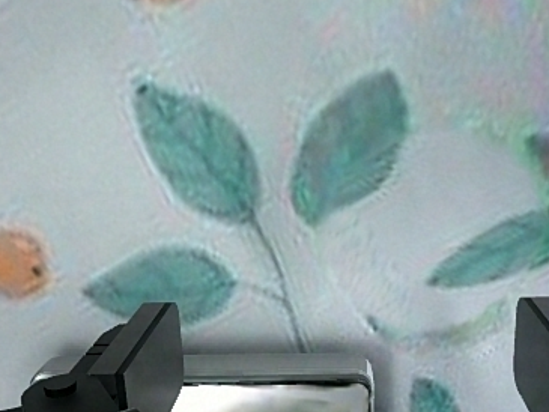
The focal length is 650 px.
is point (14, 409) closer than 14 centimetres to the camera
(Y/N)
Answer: Y
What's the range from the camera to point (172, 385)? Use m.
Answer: Point (172, 385) sits about 0.14 metres away.
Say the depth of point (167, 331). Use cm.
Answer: That's 14 centimetres.
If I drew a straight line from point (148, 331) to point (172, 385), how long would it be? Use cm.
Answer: It's about 2 centimetres.
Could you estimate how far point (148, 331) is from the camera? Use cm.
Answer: About 13 centimetres from the camera.
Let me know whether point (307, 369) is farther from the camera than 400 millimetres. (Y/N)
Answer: N
